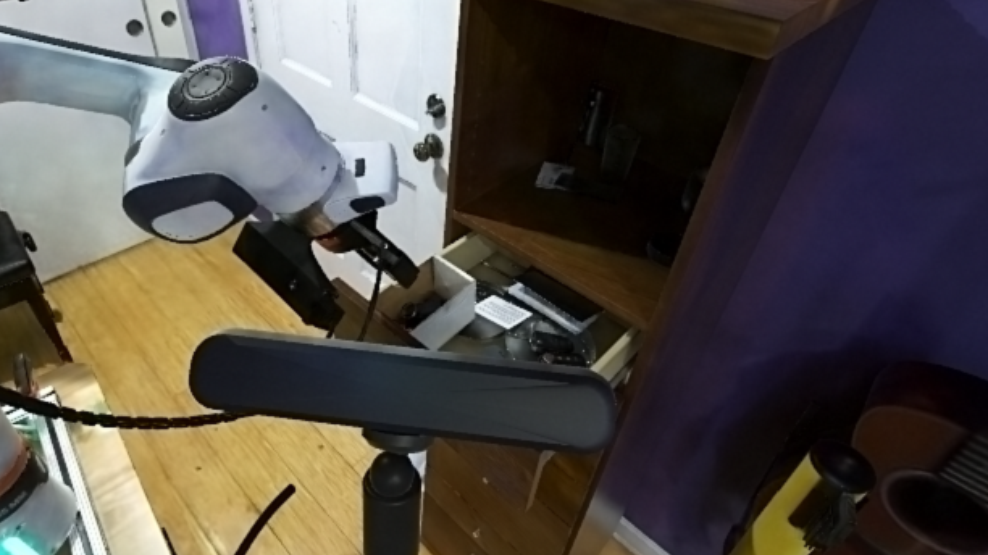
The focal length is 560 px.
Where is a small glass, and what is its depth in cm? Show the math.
Position in the image: (622, 157)
Opposite edges: (615, 182), (625, 126)
Span in pixels = sqrt((625 - 615)^2 + (182 - 126)^2) = 57 px
True span: about 9.6 cm
Distance = focal length * true span / span in pixels = 560 * 9.6 / 57 = 94.3 cm
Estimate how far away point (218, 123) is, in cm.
41.6
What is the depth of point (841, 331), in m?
0.92
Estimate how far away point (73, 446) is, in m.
0.93
